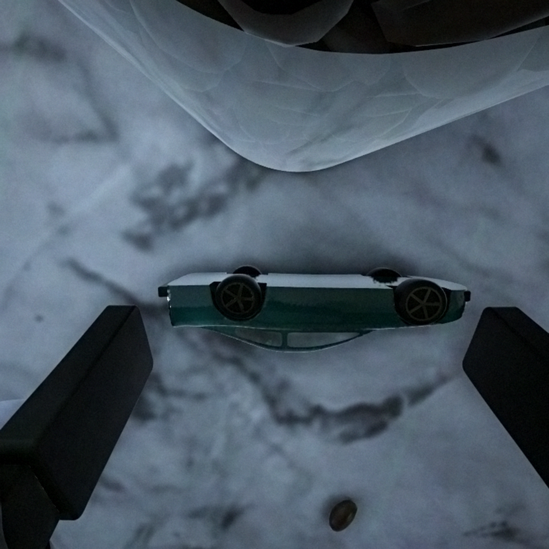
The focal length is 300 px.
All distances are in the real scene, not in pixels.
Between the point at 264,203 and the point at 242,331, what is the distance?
3.9cm

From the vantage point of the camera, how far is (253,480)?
0.332 feet

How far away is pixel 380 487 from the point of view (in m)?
0.102

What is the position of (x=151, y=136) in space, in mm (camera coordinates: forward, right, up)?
(86, -35, 40)

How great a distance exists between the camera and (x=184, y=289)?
6.6 cm

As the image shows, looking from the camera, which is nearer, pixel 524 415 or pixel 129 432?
pixel 524 415

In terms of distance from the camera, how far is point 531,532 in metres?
0.105

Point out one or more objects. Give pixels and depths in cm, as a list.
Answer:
- coffee bean [342,517]: 9.8 cm
- dark green toy car [192,300]: 6.6 cm

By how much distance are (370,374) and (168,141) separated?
0.094 m

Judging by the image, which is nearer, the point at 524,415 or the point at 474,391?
the point at 524,415

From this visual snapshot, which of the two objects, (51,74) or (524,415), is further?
(51,74)

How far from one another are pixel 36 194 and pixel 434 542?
0.172 metres

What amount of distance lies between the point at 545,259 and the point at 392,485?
88 millimetres

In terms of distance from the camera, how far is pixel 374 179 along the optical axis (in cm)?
8.8

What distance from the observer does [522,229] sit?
9.1 cm

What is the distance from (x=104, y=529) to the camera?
103 millimetres

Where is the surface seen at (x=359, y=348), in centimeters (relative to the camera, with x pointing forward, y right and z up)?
(9.5, 2.7, -2.3)

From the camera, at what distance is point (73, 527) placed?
10.3 cm
